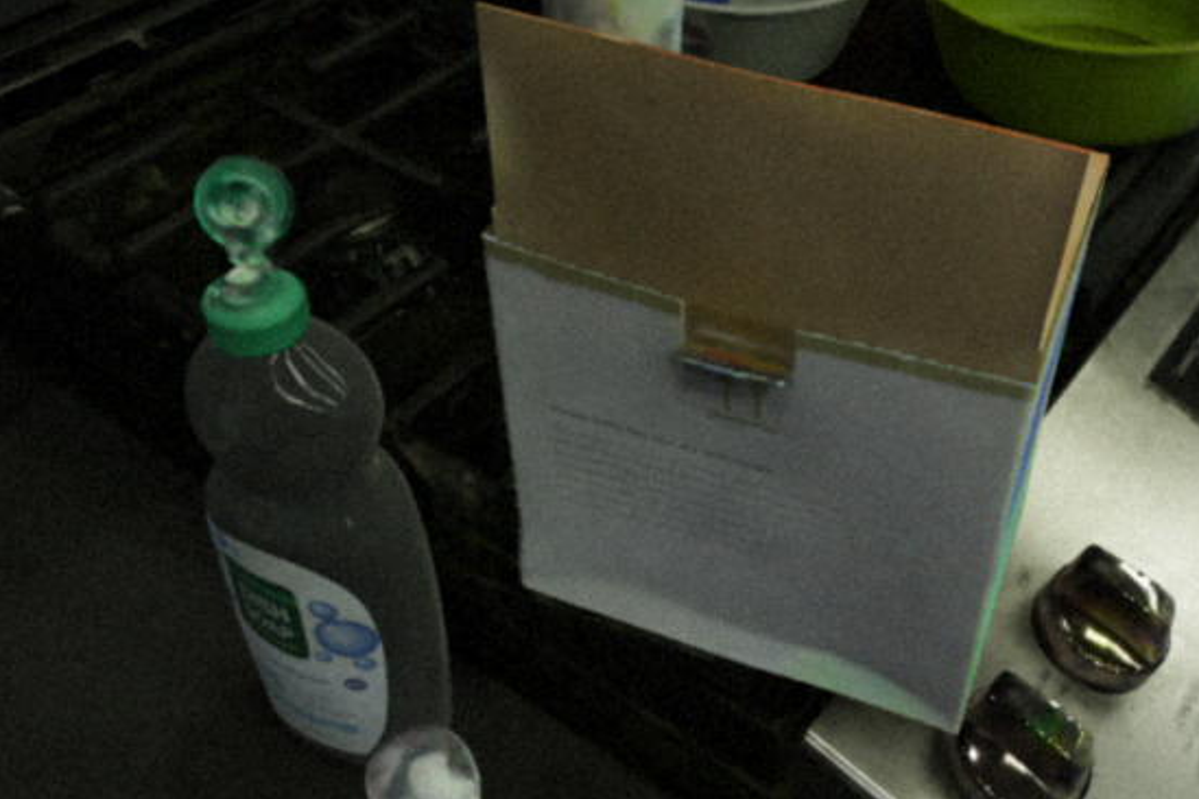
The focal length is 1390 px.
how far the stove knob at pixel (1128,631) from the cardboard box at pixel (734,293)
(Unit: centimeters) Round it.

24 centimeters.

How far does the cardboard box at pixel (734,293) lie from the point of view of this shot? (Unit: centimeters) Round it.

36 centimeters.

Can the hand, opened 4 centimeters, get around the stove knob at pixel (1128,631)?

Nope.

